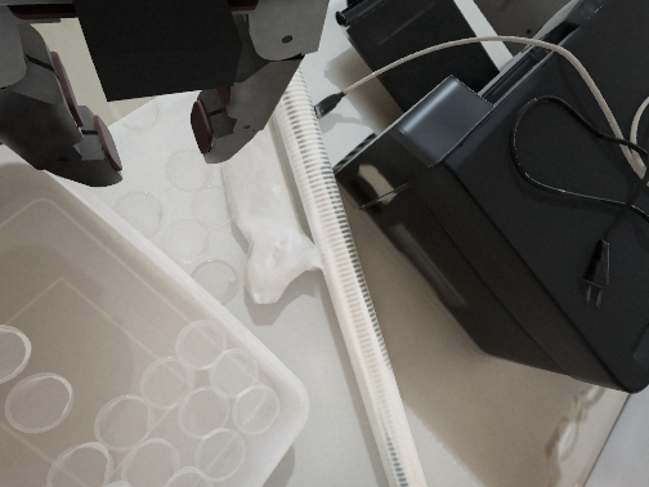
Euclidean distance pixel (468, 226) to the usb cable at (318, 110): 0.223 m
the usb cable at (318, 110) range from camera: 0.427 m
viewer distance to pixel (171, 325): 0.360 m
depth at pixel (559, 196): 0.327 m
